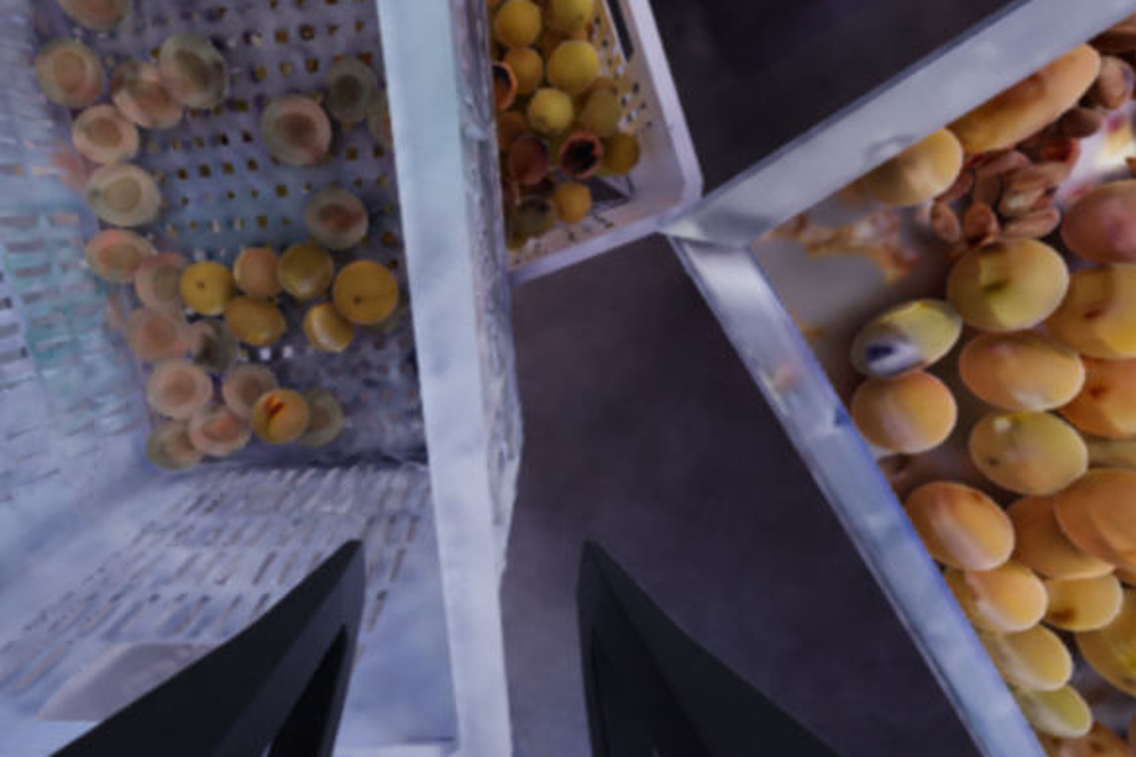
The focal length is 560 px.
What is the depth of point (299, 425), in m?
0.421
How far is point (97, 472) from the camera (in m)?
0.441
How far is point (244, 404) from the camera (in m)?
0.457
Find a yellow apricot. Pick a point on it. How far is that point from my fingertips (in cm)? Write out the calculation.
Where the fingertips would meet: at (471, 566), depth ≈ 11.1 cm
Yellow apricot: at (1013, 274), depth ≈ 24.8 cm
Ahead = object depth − fingertip depth = 24.8 − 11.1 = 13.7 cm
Right of the fingertips ≈ 23.6 cm
Down from the fingertips ≈ -7.4 cm
Straight-line distance = √(ahead² + right² + down²) = √(13.7² + 23.6² + (-7.4)²) = 28.3 cm
